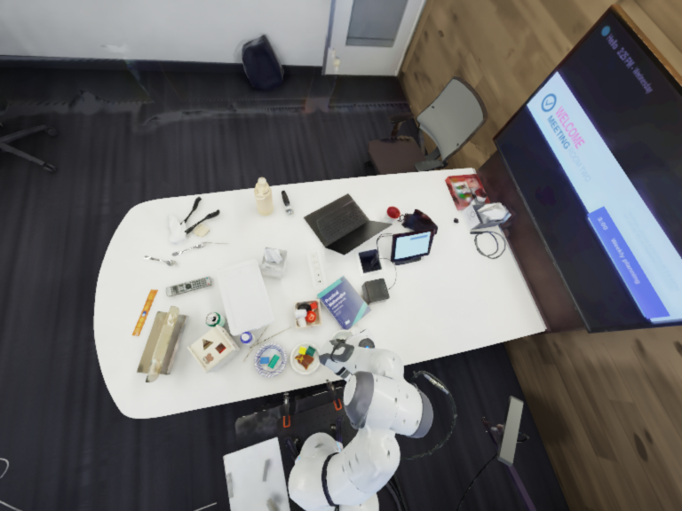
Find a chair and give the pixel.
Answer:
[455,111]

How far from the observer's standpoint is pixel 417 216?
161.9 cm

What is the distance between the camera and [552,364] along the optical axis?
194.8cm

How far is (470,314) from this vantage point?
1576 millimetres

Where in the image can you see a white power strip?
(313,255)

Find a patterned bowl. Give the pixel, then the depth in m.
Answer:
[271,373], 1.252 m

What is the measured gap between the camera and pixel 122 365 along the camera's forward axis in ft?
3.87

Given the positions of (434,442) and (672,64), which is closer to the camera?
(672,64)

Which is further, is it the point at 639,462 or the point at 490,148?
the point at 490,148

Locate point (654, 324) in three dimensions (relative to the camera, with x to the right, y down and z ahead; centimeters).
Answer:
(127.0, 27.8, 108.5)

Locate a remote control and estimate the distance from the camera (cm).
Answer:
(172, 288), 130.9 cm

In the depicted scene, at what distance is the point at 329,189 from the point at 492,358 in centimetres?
197.9

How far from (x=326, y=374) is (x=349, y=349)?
1.835ft

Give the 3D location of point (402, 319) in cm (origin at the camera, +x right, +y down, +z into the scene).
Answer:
(34.3, 35.7, 148.9)

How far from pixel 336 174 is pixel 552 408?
2.63m

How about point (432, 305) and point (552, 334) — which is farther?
point (552, 334)

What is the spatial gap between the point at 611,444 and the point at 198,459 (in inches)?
101.30

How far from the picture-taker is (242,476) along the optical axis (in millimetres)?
996

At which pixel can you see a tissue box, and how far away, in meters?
[272, 261], 1.340 meters

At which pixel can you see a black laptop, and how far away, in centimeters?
(349,228), 161.8 centimeters

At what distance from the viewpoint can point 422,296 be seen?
5.121ft

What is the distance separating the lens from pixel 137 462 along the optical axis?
1.64 metres

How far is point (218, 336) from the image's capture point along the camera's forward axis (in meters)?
1.17
